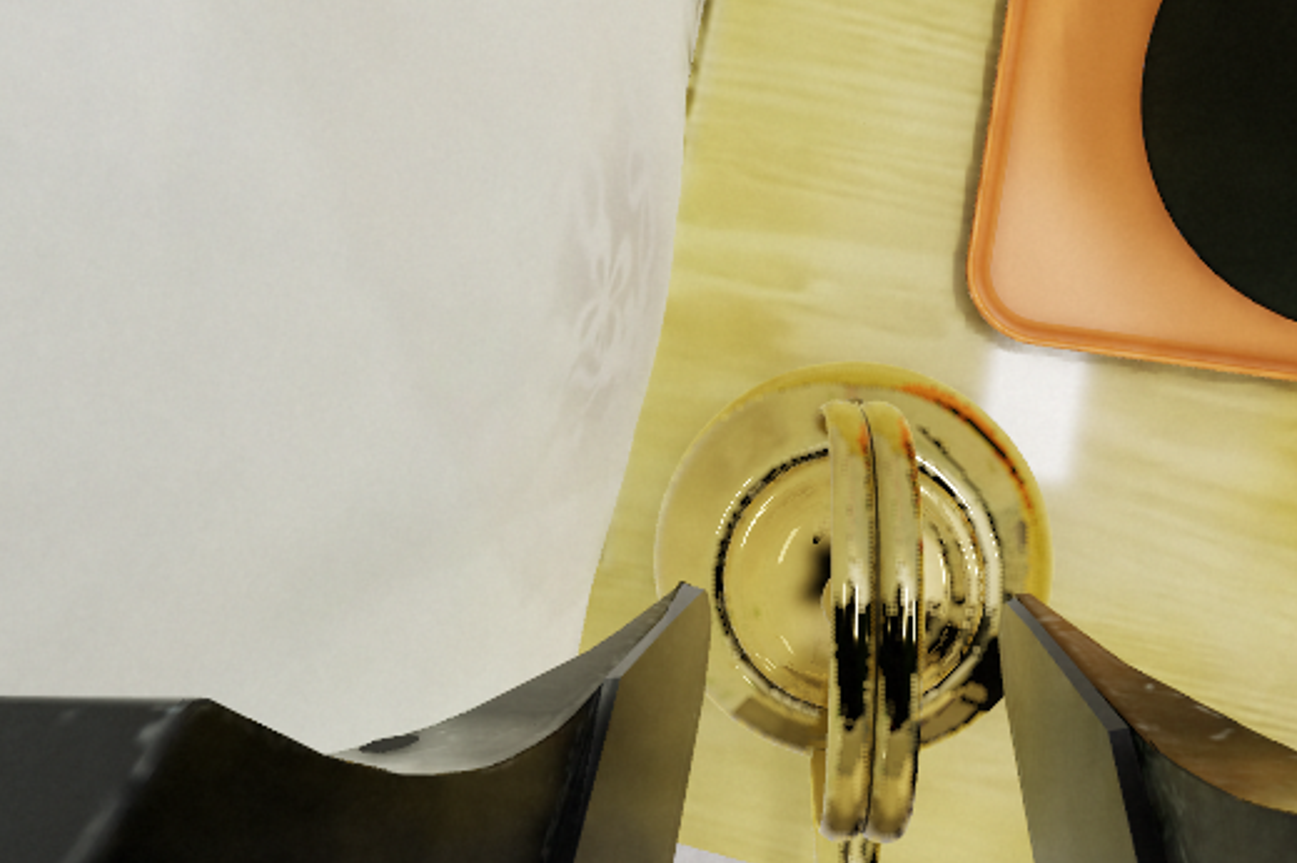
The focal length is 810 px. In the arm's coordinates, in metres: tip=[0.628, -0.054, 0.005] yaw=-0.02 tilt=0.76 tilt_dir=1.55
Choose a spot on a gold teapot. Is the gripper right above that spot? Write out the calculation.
Gold teapot: at (831, 420)
Where the gripper would land: (848, 576)
Error right in the image: about -0.004 m
Error up in the image: about 0.029 m
Image right, in the arm's axes = (cos(yaw), sin(yaw)) = (cos(-0.02), sin(-0.02)) = (1.000, -0.020)
Image up, in the arm's axes = (-sin(yaw), cos(yaw)) = (0.020, 1.000)
Move = error right * image right + error up * image up = -0.004 * (1.000, -0.020) + 0.029 * (0.020, 1.000) = (-0.003, 0.029) m
New position = tip + move = (0.628, -0.054) + (-0.003, 0.029) = (0.625, -0.025) m
Length of the move = sqrt((-0.003)^2 + 0.029^2) = 0.029 m
Lined up (within 0.02 m)? 0.029 >= 0.02, so no
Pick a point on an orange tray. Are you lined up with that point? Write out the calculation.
Orange tray: at (1088, 243)
Where the gripper would land: (848, 576)
Error right in the image: about 0.090 m
Error up in the image: about 0.096 m
Image right, in the arm's axes = (cos(yaw), sin(yaw)) = (cos(-0.02), sin(-0.02)) = (1.000, -0.020)
Image up, in the arm's axes = (-sin(yaw), cos(yaw)) = (0.020, 1.000)
Move = error right * image right + error up * image up = 0.090 * (1.000, -0.020) + 0.096 * (0.020, 1.000) = (0.092, 0.094) m
New position = tip + move = (0.628, -0.054) + (0.092, 0.094) = (0.720, 0.040) m
Length of the move = sqrt(0.092^2 + 0.094^2) = 0.132 m
Lined up (within 0.02 m)? 0.132 >= 0.02, so no
